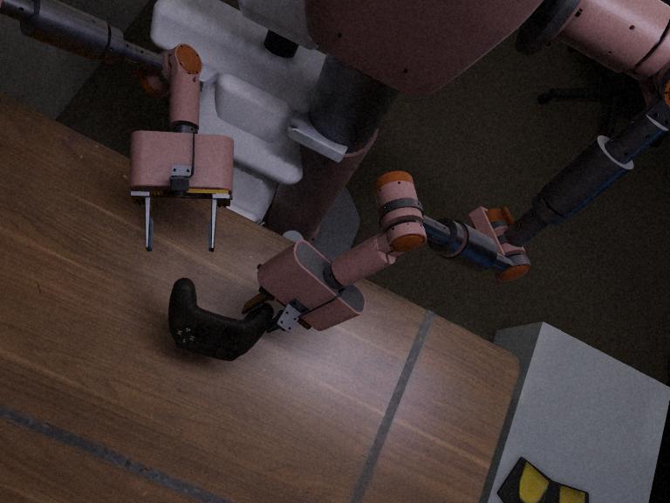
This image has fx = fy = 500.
Input: What's the depth to the black game controller located at [213, 329]?
Output: 766 millimeters
Input: how far pixel [439, 99] from the black game controller located at [213, 329]
Output: 1744 millimeters
Input: What's the camera depth reading for pixel [234, 387]?
Output: 891 millimeters
Input: I need to know which of pixel [359, 260] and pixel [439, 99] is farther from the camera.
Output: pixel [439, 99]
